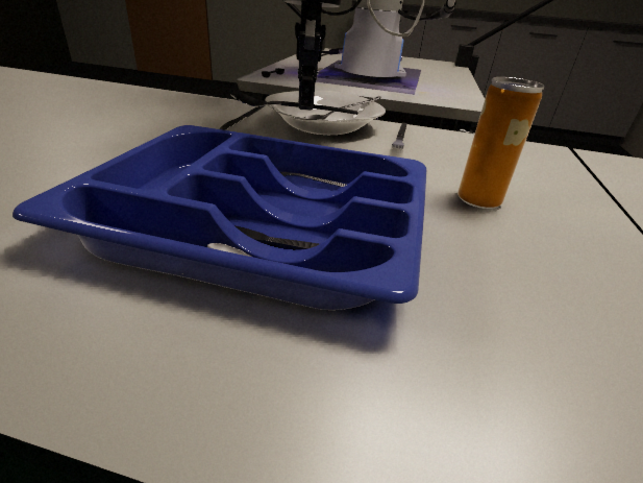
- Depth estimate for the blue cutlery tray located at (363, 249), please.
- 13.0in
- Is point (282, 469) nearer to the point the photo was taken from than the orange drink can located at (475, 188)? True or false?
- true
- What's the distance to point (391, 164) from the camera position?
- 19.1in
